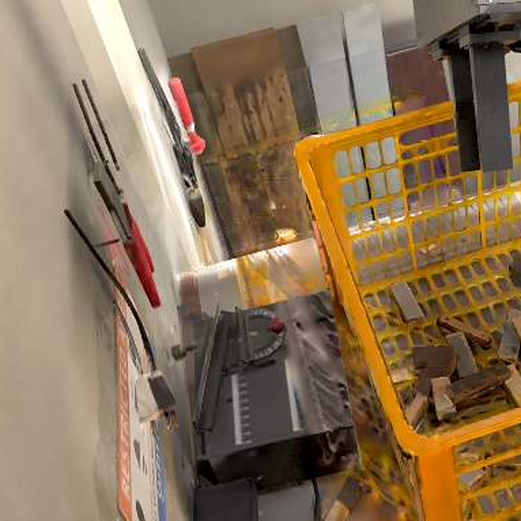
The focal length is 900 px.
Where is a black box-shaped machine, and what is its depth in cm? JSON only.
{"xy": [275, 418], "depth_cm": 86.6}
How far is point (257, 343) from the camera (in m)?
0.932
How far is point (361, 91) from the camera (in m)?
1.833
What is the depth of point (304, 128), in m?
1.872
